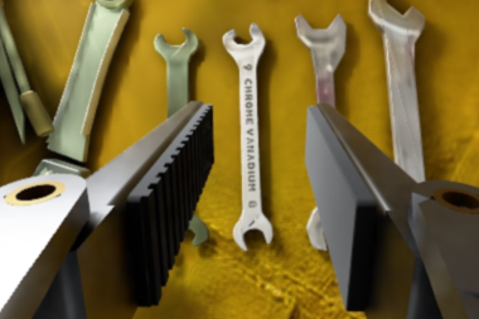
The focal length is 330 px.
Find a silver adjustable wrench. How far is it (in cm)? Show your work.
Pixel: (95, 38)
Endpoints: (74, 60), (108, 70)
Size in the image = √((108 - 74)² + (70 - 60)²) = 35 px
Real size ≈ 1.8 cm
Distance from the camera = focal length × real size / size in the image = 330 × 1.8 / 35 = 17.0 cm
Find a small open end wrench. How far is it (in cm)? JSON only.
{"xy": [177, 53], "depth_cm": 18.2}
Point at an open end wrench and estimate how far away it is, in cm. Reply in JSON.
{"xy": [329, 56], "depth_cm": 18.1}
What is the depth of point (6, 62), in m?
0.167
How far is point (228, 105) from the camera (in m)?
0.182
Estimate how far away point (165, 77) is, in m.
0.184
